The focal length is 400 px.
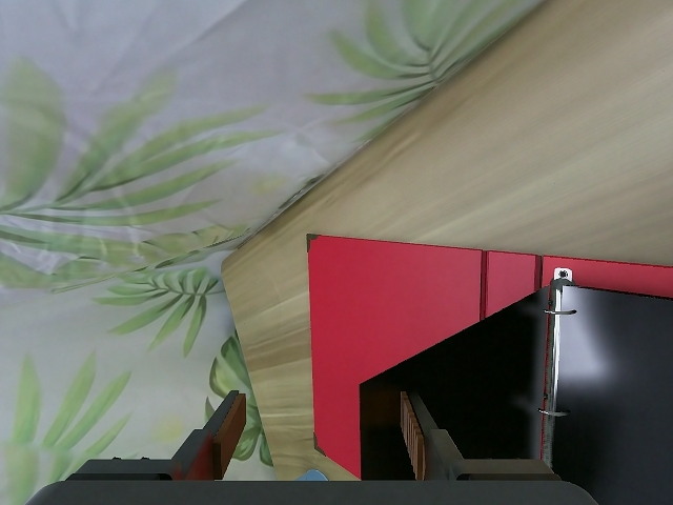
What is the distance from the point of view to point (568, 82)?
0.981 ft

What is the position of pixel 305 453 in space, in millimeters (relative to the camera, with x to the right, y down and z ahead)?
(-49, 318, 627)

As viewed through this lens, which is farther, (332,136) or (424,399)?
(332,136)

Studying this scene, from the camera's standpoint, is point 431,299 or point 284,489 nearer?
point 284,489

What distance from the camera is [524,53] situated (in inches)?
12.58

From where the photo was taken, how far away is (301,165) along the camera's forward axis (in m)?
0.475

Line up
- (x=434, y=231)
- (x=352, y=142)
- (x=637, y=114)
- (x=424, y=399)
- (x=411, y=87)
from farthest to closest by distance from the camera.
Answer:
(x=352, y=142) > (x=434, y=231) > (x=411, y=87) > (x=637, y=114) > (x=424, y=399)

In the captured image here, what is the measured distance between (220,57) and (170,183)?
18.7cm

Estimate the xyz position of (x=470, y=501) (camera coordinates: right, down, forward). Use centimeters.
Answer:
(3.0, 5.5, 8.8)

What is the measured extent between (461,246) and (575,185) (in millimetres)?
110

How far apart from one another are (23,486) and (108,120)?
0.528 metres

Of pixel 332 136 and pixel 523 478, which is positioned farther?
pixel 332 136

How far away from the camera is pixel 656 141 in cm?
26.5

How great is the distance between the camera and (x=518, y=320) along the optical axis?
26.8cm

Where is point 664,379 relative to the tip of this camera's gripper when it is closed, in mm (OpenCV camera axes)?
(223, 15, 87)

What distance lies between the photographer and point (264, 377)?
694 mm

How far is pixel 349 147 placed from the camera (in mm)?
460

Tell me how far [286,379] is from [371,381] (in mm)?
513

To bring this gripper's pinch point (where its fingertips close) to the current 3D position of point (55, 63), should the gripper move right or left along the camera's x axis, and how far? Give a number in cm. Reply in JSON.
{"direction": "left", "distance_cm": 15.7}

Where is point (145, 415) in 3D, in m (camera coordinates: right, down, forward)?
(-0.307, 0.261, 0.639)

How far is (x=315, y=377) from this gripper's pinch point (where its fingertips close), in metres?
0.412

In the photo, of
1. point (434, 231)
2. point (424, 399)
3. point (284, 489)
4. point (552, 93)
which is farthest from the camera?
point (434, 231)

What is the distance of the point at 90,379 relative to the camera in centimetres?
61.8

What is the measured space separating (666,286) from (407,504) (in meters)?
0.277

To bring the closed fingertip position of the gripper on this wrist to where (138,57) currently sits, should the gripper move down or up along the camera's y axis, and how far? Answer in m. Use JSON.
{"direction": "up", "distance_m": 0.185}

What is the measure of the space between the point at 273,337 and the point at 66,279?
309mm

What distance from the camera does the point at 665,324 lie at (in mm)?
259
